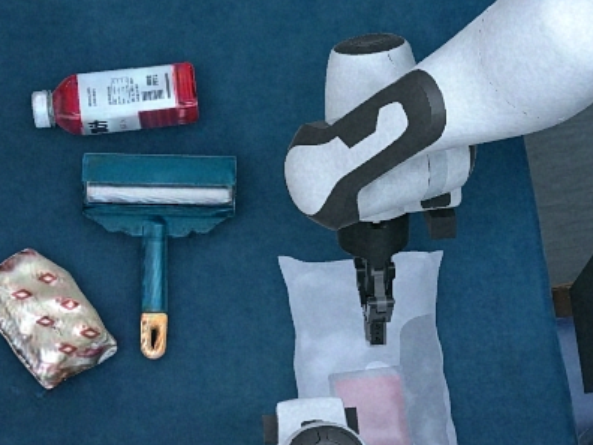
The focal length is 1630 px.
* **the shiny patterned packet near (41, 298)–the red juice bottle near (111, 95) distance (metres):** 0.24
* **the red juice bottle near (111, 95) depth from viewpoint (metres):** 1.80
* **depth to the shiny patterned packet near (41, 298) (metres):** 1.75
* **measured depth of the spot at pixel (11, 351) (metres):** 1.77
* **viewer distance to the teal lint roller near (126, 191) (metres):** 1.78
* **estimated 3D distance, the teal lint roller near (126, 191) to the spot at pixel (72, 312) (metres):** 0.15
